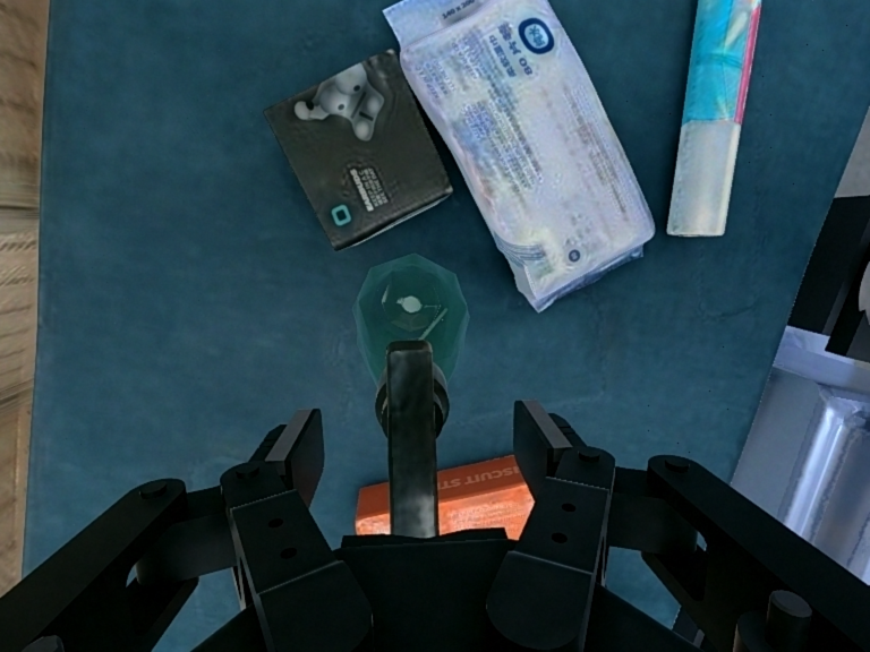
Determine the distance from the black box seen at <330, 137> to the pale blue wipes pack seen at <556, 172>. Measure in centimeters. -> Just about 16.4 centimeters.
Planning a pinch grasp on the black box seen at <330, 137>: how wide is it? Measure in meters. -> It's about 0.099 meters across.
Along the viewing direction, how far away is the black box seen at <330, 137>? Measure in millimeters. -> Depth: 325 millimeters.
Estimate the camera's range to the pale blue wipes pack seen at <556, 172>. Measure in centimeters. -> 33.6 centimeters, roughly.
